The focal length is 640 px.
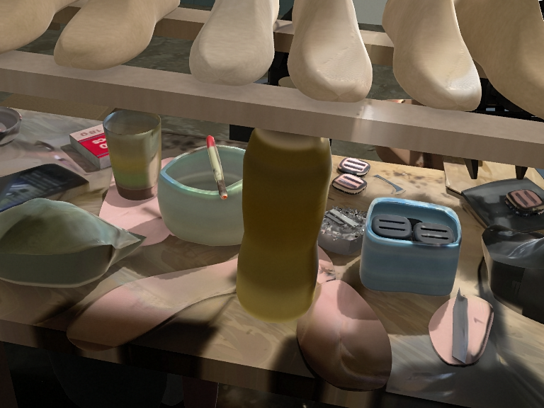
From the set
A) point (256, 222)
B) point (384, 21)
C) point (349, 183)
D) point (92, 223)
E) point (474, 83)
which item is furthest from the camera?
point (349, 183)

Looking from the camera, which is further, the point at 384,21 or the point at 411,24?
the point at 384,21

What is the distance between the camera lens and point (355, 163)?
0.950 meters

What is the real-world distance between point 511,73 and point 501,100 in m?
0.246

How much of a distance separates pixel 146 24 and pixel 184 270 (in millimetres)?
279

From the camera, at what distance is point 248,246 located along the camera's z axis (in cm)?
62.8

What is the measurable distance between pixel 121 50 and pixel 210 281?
0.924 feet

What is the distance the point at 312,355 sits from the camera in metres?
0.628

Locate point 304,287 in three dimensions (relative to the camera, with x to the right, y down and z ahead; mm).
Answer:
(32, 84, 641)

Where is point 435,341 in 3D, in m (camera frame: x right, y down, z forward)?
(0.168, 0.142, 0.656)

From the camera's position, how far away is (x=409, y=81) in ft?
1.754

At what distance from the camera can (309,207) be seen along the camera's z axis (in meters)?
0.582

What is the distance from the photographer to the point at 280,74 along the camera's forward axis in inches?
43.96

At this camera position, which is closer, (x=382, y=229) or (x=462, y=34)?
(x=462, y=34)

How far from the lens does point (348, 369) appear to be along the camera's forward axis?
2.007 ft

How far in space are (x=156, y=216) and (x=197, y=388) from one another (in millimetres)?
516

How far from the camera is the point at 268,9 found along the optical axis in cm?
59.0
